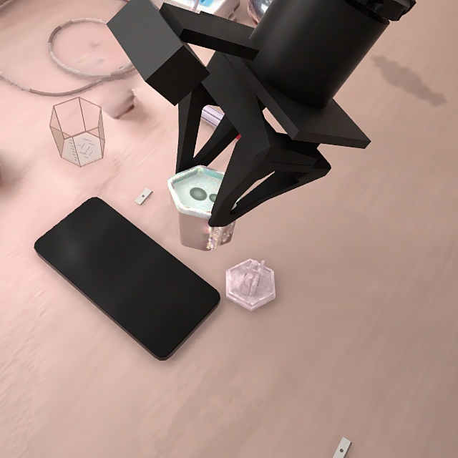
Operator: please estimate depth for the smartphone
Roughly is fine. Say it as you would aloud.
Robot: Forty-six centimetres
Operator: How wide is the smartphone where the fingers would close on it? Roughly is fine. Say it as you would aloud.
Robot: Seven centimetres
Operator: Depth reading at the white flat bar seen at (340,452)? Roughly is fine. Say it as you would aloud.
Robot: Thirty-eight centimetres
